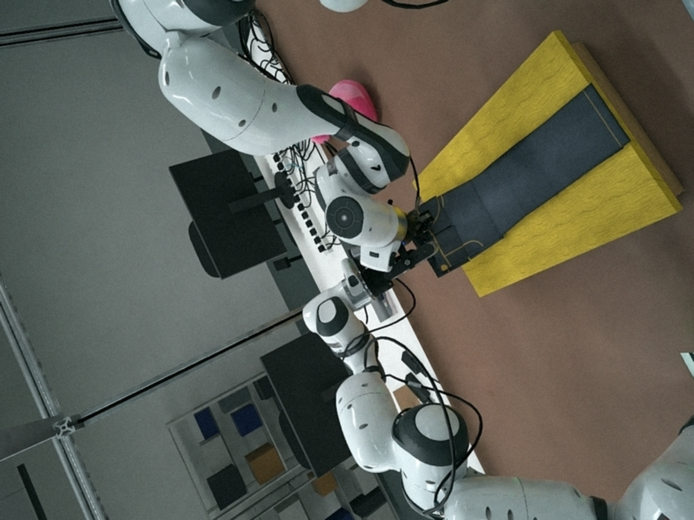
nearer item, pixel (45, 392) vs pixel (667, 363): pixel (667, 363)
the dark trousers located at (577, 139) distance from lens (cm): 78.0
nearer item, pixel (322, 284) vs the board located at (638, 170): board located at (638, 170)
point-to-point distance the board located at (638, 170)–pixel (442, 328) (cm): 91.3
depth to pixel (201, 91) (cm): 54.3
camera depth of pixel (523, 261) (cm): 100.2
